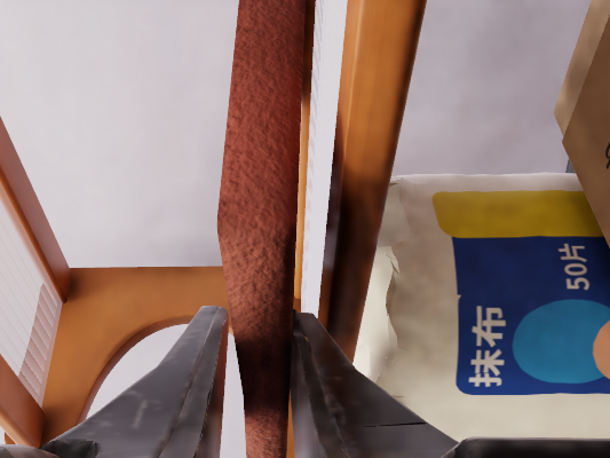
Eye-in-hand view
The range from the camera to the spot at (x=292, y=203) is 10.2cm.
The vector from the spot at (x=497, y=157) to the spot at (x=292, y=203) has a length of 34.7cm.
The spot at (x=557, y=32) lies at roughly 39.1cm from the camera.
